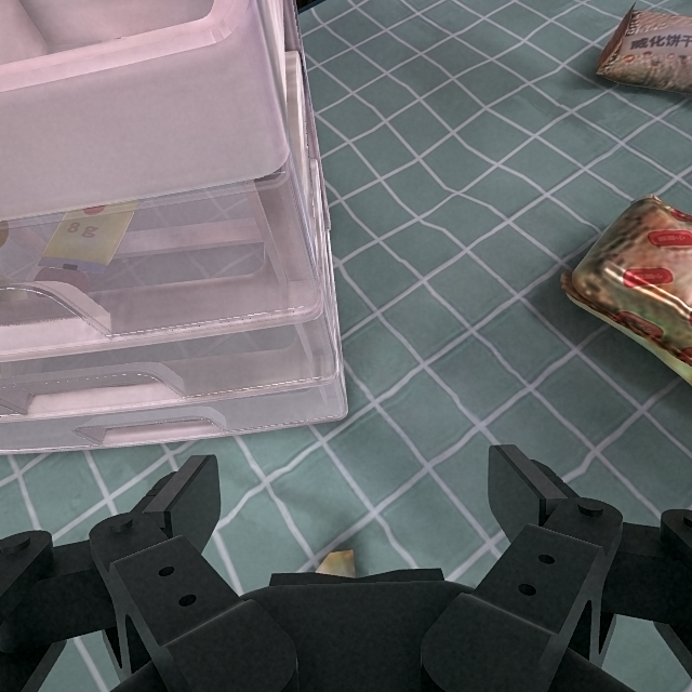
Question: Which is the more distant of the spot at [447, 441] and the brown snack packet near [660, 36]?
Answer: the brown snack packet near [660, 36]

Question: What is the depth value of the spot at [371, 442] (inches)?
Answer: 10.1 in

Question: I want to know how far the spot at [16, 162] is from the camera. In inches, please.
Answer: 3.4 in

Question: Checking: how far is the spot at [420, 353] from my camera right now (inches)?
Answer: 11.0 in

Question: Quick one: depth of the spot at [422, 517] (inches)?
Answer: 9.4 in

